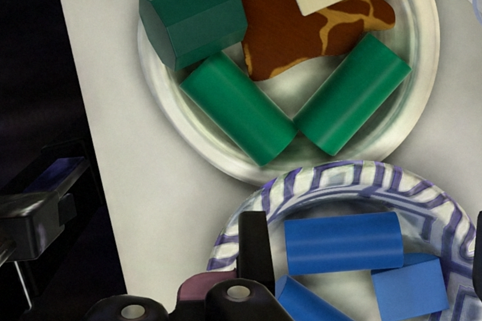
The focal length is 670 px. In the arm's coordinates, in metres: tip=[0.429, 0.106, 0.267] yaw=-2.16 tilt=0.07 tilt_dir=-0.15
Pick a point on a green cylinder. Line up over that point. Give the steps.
Green cylinder: at (232, 88)
Where the gripper would land: (311, 107)
Gap right in the picture ≈ -0.041 m
Gap up in the picture ≈ 0.010 m
Picture right, in the arm's axes = (cos(yaw), sin(yaw)) = (cos(-2.16), sin(-2.16)) = (-0.556, -0.831)
Picture up, in the arm's axes = (-sin(yaw), cos(yaw)) = (0.831, -0.556)
Move = gap right * picture right + gap up * picture up = -0.041 * (-0.556, -0.831) + 0.010 * (0.831, -0.556) = (0.031, 0.029) m
Goal = tip + move = (0.429, 0.106) + (0.031, 0.029) = (0.460, 0.135) m
Distance to move = sqrt(0.031^2 + 0.029^2) = 0.042 m
Lined up to begin with (within 0.02 m)? 0.042 >= 0.02, so no
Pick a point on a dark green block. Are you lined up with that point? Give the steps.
Dark green block: at (208, 25)
Where the gripper would land: (311, 107)
Gap right in the picture ≈ -0.051 m
Gap up in the picture ≈ 0.043 m
Picture right, in the arm's axes = (cos(yaw), sin(yaw)) = (cos(-2.16), sin(-2.16)) = (-0.556, -0.831)
Picture up, in the arm's axes = (-sin(yaw), cos(yaw)) = (0.831, -0.556)
Move = gap right * picture right + gap up * picture up = -0.051 * (-0.556, -0.831) + 0.043 * (0.831, -0.556) = (0.064, 0.018) m
Goal = tip + move = (0.429, 0.106) + (0.064, 0.018) = (0.493, 0.124) m
Distance to move = sqrt(0.064^2 + 0.018^2) = 0.066 m
Lined up (within 0.02 m)? 0.066 >= 0.02, so no
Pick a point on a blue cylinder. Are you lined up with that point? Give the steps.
Blue cylinder: at (315, 246)
Where the gripper would land: (311, 107)
Gap right in the picture ≈ 0.003 m
Gap up in the picture ≈ -0.073 m
Picture right, in the arm's axes = (cos(yaw), sin(yaw)) = (cos(-2.16), sin(-2.16)) = (-0.556, -0.831)
Picture up, in the arm's axes = (-sin(yaw), cos(yaw)) = (0.831, -0.556)
Move = gap right * picture right + gap up * picture up = 0.003 * (-0.556, -0.831) + (-0.073) * (0.831, -0.556) = (-0.062, 0.038) m
Goal = tip + move = (0.429, 0.106) + (-0.062, 0.038) = (0.367, 0.144) m
Distance to move = sqrt((-0.062)^2 + 0.038^2) = 0.073 m
Lined up (within 0.02 m)? 0.073 >= 0.02, so no
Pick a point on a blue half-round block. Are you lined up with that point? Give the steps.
Blue half-round block: at (412, 296)
Where the gripper would land: (311, 107)
Gap right in the picture ≈ 0.056 m
Gap up in the picture ≈ -0.103 m
Picture right, in the arm's axes = (cos(yaw), sin(yaw)) = (cos(-2.16), sin(-2.16)) = (-0.556, -0.831)
Picture up, in the arm's axes = (-sin(yaw), cos(yaw)) = (0.831, -0.556)
Move = gap right * picture right + gap up * picture up = 0.056 * (-0.556, -0.831) + (-0.103) * (0.831, -0.556) = (-0.117, 0.011) m
Goal = tip + move = (0.429, 0.106) + (-0.117, 0.011) = (0.312, 0.117) m
Distance to move = sqrt((-0.117)^2 + 0.011^2) = 0.118 m
Lined up (within 0.02 m)? 0.118 >= 0.02, so no
